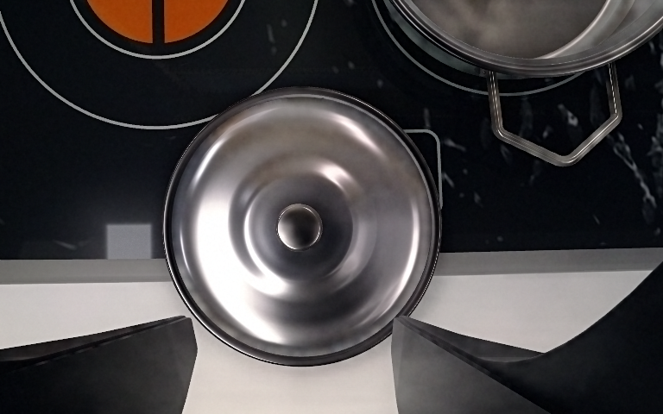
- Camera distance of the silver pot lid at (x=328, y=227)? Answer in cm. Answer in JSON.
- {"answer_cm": 17.3}
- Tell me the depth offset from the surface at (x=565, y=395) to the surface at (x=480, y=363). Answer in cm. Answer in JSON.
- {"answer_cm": 2.1}
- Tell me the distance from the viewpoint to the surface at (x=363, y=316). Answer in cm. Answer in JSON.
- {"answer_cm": 17.5}
